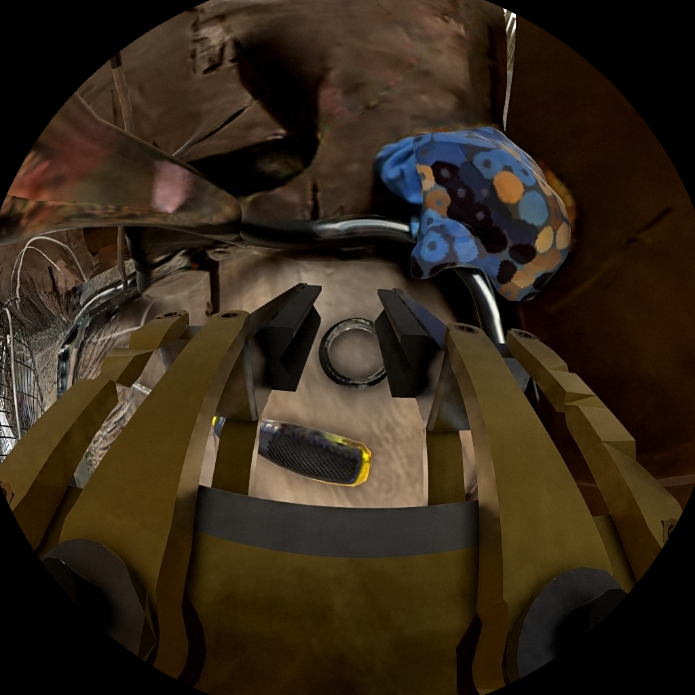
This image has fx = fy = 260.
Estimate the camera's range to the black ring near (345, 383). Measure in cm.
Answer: The black ring near (345, 383) sits about 19.1 cm away.
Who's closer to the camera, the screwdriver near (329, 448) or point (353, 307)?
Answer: The screwdriver near (329, 448) is closer.
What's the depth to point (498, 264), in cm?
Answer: Approximately 18.1 cm.
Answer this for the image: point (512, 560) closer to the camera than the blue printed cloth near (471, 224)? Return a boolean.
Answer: True
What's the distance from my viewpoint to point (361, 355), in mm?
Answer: About 204 mm.
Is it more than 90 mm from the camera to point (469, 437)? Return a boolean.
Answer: True
